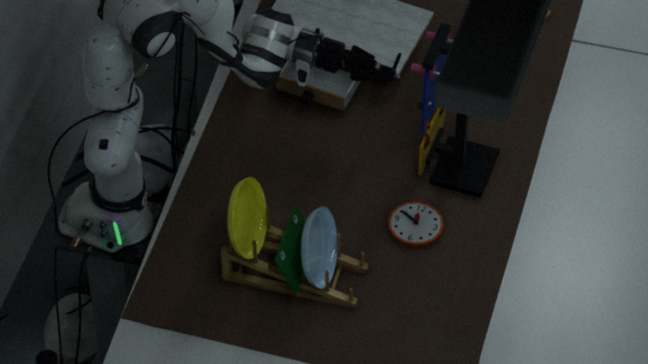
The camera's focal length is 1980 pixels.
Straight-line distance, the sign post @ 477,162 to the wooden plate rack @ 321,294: fifty-five centimetres.
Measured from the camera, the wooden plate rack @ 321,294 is four hundred forty-three centimetres away.
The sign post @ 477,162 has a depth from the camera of four hundred seventy-one centimetres.
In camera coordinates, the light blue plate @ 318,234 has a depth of four hundred forty-three centimetres.
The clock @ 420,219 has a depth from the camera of four hundred sixty centimetres.
